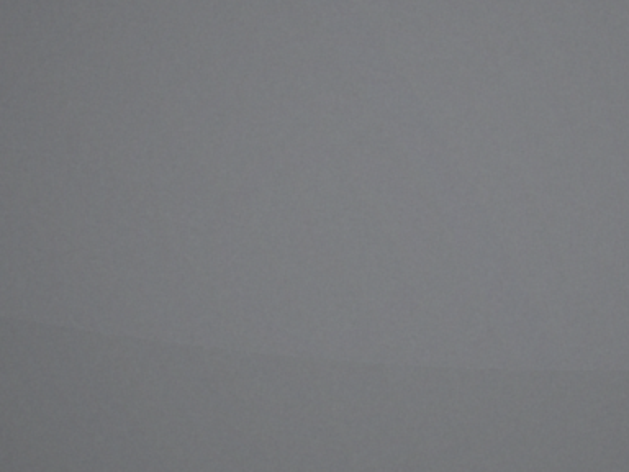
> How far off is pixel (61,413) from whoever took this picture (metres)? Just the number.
0.033
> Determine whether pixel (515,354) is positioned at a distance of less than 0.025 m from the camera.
Nope
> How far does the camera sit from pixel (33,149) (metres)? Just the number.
0.033
